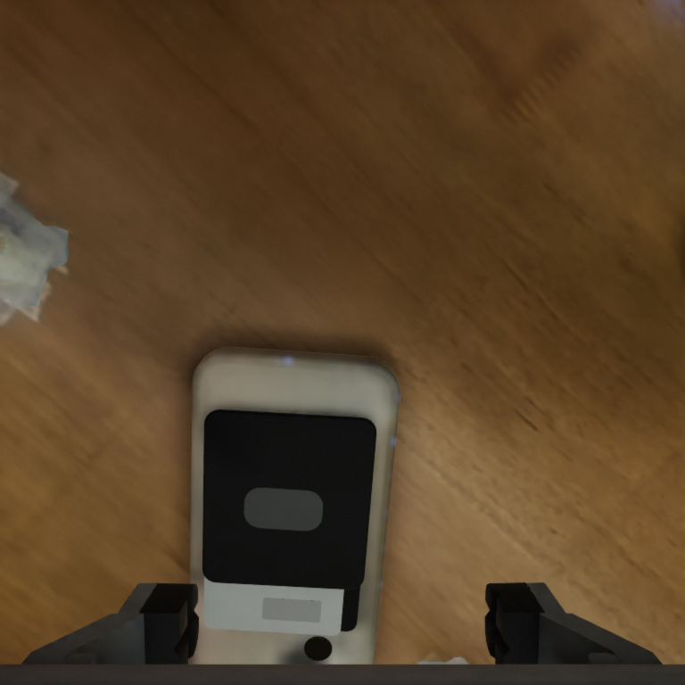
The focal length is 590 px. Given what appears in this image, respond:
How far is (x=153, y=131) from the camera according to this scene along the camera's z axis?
0.195 metres

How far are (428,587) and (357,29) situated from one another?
206mm

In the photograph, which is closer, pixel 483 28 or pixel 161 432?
pixel 483 28

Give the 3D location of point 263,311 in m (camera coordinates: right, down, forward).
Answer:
(-0.028, -0.011, 0.209)

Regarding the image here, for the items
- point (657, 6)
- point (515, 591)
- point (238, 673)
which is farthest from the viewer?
point (657, 6)

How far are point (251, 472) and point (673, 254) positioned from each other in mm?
166

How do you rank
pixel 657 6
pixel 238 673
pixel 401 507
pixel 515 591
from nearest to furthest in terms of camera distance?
1. pixel 238 673
2. pixel 515 591
3. pixel 657 6
4. pixel 401 507

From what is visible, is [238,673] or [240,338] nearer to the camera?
[238,673]

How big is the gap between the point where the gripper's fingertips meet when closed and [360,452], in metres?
0.059

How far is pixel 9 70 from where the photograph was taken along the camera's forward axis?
190mm

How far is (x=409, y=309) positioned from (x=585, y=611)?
0.145 meters

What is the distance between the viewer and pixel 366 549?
21.4 centimetres

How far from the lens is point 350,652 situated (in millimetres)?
227

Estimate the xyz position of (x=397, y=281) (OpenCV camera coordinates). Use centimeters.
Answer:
(1.9, -2.1, 20.7)

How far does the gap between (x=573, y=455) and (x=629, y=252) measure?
77 millimetres

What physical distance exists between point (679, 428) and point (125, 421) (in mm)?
206

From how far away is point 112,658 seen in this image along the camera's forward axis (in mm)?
129

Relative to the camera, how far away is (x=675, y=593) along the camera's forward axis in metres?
0.236

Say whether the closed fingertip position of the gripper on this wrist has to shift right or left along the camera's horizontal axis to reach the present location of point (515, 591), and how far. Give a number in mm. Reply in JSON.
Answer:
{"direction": "right", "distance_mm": 43}

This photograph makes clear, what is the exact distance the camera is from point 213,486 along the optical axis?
0.682 feet

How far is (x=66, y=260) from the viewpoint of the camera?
20.5 cm

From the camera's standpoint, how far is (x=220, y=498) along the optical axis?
0.686ft

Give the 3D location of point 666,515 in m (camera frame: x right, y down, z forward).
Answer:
(0.126, 0.067, 0.228)

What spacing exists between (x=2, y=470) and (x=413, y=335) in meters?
0.163

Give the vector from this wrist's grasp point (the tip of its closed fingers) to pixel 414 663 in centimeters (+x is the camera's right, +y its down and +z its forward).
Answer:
(3.0, 6.3, 8.8)

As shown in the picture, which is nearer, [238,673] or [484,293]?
[238,673]

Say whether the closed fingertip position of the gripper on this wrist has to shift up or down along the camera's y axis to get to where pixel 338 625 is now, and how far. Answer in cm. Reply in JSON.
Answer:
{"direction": "down", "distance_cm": 3.7}
